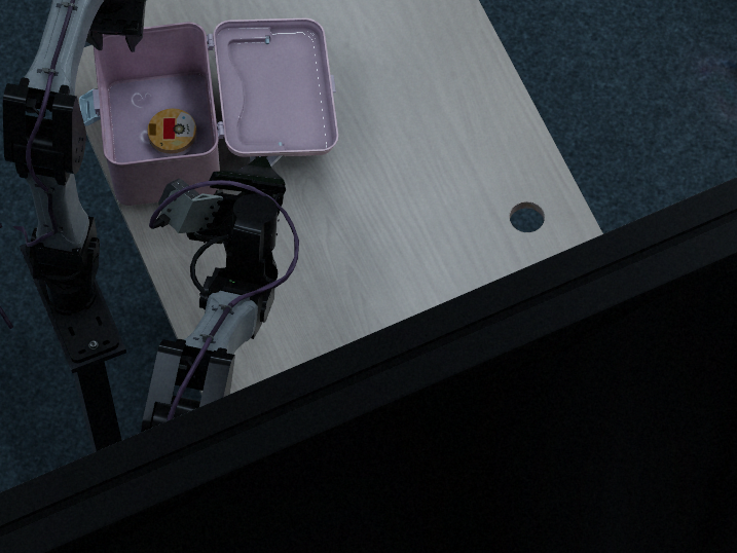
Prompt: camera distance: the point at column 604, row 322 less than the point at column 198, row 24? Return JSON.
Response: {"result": true}

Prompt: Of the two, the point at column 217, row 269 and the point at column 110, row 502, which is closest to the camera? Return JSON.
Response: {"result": "point at column 110, row 502"}

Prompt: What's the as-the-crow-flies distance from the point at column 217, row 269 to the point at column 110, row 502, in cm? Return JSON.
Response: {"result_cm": 157}

